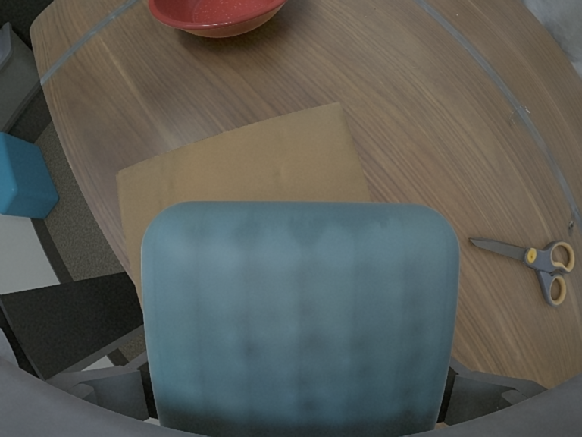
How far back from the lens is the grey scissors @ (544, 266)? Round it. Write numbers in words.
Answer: twenty-two centimetres
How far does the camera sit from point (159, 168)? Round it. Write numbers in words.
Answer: fifteen centimetres
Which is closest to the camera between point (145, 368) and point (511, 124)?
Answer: point (145, 368)
